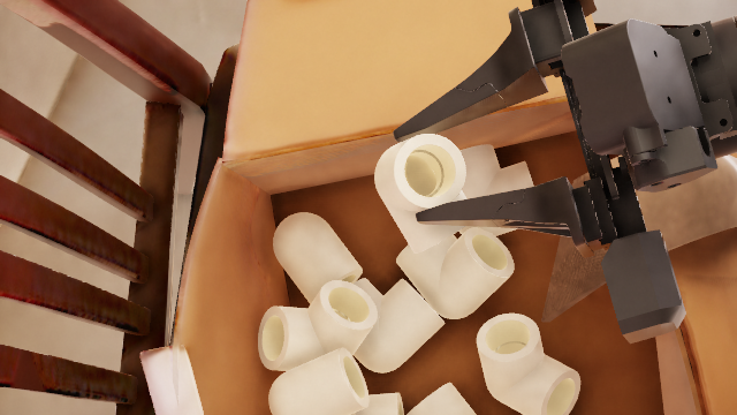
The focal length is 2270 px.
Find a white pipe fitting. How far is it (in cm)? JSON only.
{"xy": [419, 181], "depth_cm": 103.6}
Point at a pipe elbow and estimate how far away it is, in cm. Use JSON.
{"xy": [537, 372], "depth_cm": 117.5}
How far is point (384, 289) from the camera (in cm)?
122.7
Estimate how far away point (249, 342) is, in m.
1.18
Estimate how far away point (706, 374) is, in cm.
109.4
